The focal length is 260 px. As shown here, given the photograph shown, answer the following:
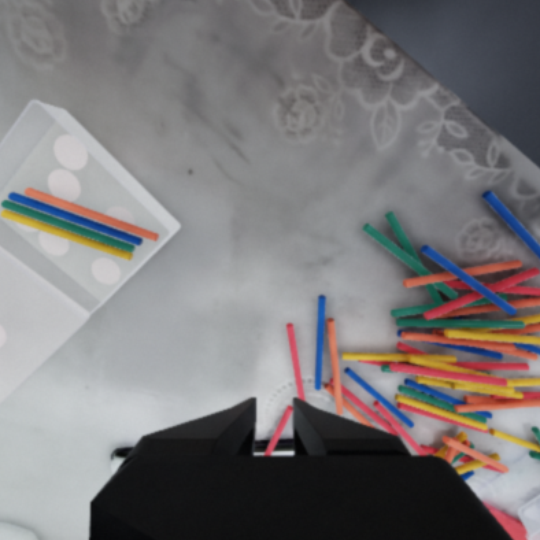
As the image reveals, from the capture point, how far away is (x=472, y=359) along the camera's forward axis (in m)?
0.188

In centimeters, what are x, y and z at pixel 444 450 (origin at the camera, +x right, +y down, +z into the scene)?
(13.6, 13.8, 21.0)

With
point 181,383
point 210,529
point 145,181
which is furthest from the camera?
point 181,383

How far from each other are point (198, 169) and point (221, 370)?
141 mm

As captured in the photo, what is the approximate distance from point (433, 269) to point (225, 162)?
0.143 meters

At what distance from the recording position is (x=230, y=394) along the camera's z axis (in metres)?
0.208

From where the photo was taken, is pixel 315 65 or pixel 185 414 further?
pixel 185 414

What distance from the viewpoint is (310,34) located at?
0.122 m

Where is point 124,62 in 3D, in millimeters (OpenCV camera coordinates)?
(-74, -106, 130)

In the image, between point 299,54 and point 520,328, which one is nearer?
point 299,54

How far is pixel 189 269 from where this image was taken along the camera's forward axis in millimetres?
171

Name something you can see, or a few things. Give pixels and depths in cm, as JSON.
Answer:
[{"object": "blue stick", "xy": [320, 351], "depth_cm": 18.4}, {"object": "green stick", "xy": [69, 225], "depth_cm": 15.7}, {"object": "red stick", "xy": [299, 387], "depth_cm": 19.7}]

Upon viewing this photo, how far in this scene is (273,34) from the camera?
123 mm

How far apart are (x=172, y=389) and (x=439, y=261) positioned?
8.01 inches

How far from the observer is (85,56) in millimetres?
130

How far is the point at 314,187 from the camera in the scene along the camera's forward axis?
149mm

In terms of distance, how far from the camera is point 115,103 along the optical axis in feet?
0.450

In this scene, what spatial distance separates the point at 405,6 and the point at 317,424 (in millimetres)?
421
